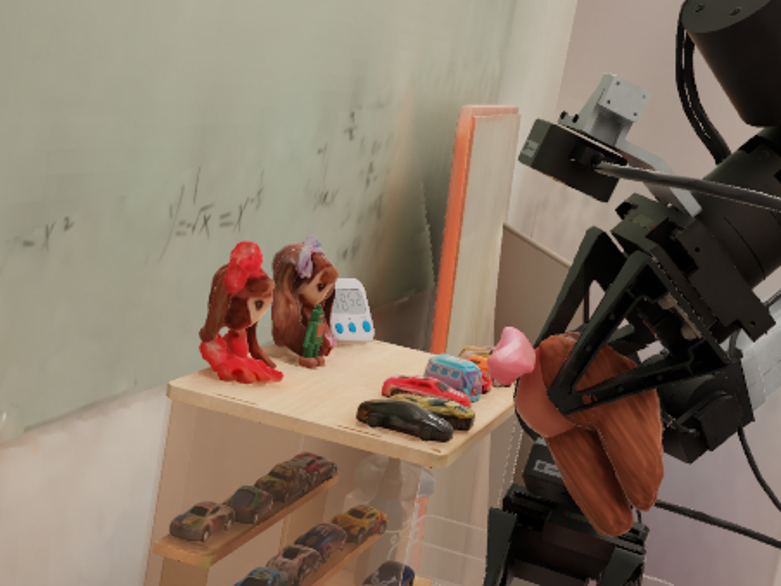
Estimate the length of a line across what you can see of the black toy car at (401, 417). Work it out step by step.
Actual size ~ 7.0 cm
Edges: (357, 406), (454, 431)
Size in the image = sqrt((454 - 357)**2 + (431 - 406)**2) = 100 px
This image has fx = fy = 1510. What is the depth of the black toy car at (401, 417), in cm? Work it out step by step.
Distance = focal length * actual size / size in the image = 1510 * 7.0 / 100 = 105.7 cm
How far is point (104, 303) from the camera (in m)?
1.309
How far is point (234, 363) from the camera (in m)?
1.121
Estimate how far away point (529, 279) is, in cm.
219.9
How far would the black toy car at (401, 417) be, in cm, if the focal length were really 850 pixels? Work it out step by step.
Distance = focal length * actual size / size in the image = 850 * 7.0 / 100 = 59.5 cm
